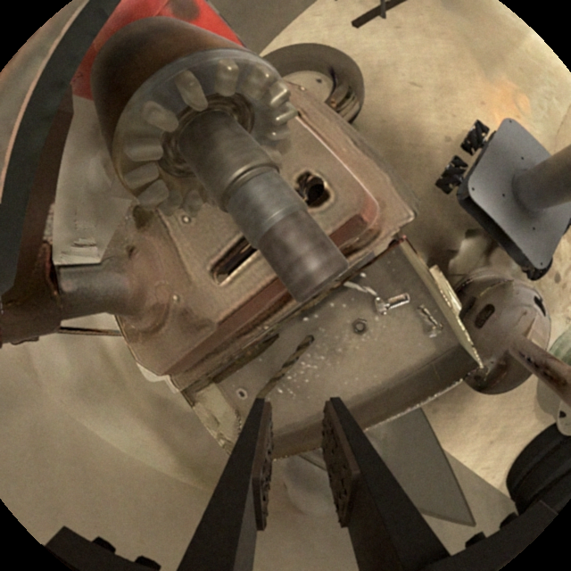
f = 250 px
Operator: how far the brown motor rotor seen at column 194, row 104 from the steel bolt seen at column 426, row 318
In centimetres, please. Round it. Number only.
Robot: 25
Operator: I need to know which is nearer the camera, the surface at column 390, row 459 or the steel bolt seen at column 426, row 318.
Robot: steel bolt seen at column 426, row 318
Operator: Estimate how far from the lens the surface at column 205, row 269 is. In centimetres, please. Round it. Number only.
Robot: 19
